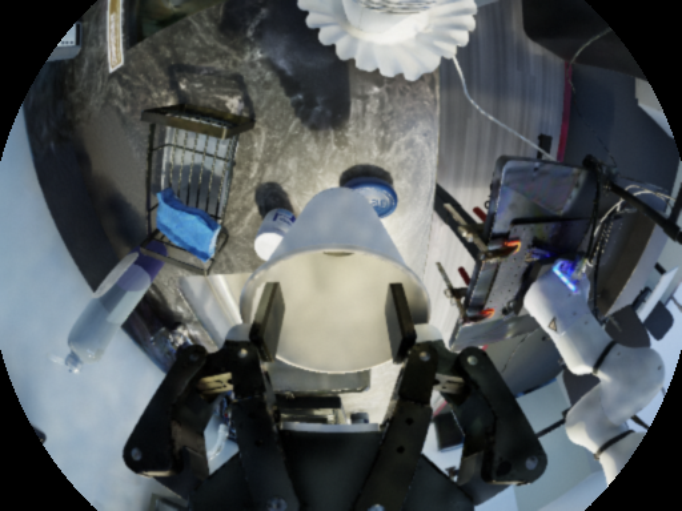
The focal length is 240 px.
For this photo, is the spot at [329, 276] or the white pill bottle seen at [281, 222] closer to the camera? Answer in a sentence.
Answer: Pretty sure it's the spot at [329, 276].
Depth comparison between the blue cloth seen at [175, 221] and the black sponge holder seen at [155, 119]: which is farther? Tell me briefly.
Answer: The blue cloth.
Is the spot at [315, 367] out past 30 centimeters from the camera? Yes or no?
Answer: No
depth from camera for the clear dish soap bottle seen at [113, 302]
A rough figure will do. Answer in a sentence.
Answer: I'd estimate 23 centimeters.
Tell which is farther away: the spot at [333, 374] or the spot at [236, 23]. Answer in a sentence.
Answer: That would be the spot at [333, 374].
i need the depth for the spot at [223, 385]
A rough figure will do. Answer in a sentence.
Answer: Its depth is about 8 centimeters.
